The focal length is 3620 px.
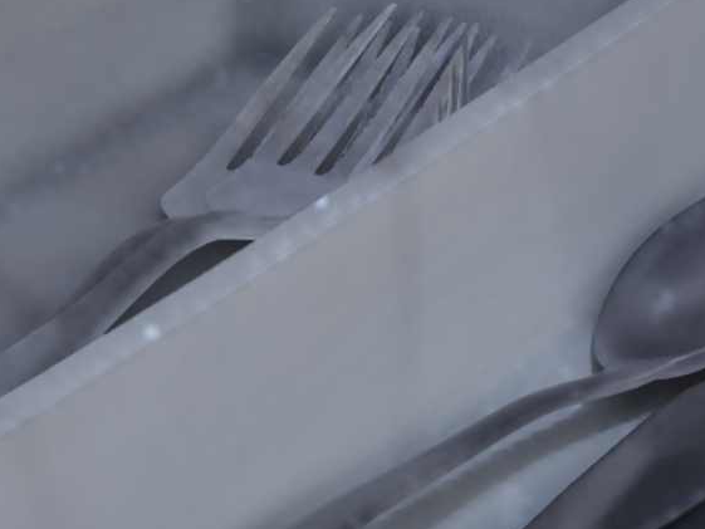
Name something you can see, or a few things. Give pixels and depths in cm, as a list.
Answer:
- fork (278, 195): 56.5 cm
- spoon (612, 512): 47.4 cm

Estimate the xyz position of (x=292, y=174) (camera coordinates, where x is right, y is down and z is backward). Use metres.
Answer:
(-0.010, -0.014, -0.572)

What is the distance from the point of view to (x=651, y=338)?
537mm

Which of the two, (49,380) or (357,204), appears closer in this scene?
(49,380)

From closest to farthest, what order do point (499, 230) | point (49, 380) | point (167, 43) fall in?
point (49, 380) → point (499, 230) → point (167, 43)

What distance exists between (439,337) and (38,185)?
0.313 ft

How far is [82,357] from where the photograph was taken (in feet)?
1.429

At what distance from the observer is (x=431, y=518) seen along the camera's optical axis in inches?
19.28

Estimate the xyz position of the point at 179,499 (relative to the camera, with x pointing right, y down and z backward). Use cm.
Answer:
(-2.2, 2.9, -45.3)

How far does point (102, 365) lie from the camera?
43.5cm

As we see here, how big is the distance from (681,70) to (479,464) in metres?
0.088

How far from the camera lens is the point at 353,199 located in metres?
0.481

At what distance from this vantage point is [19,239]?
55.7cm

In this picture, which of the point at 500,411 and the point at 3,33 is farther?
the point at 3,33

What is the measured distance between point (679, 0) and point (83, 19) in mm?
97

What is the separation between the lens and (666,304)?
0.544m

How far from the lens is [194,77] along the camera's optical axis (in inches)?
24.06
